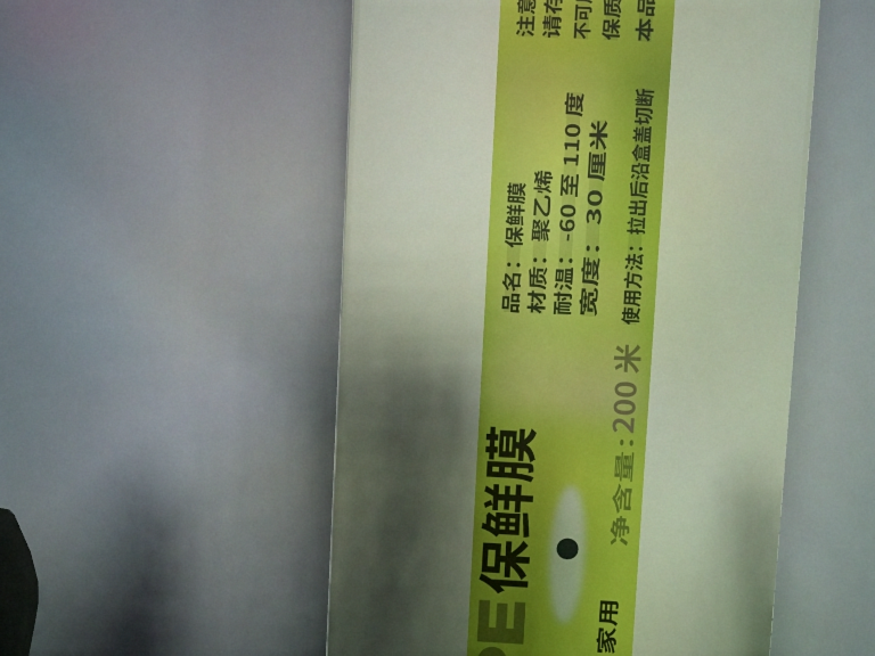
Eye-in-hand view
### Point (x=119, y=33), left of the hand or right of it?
left

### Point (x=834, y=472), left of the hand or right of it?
right

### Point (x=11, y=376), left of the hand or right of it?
left

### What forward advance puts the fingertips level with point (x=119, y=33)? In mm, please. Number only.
112

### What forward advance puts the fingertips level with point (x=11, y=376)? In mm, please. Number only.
76

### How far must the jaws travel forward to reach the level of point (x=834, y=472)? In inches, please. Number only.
2.4

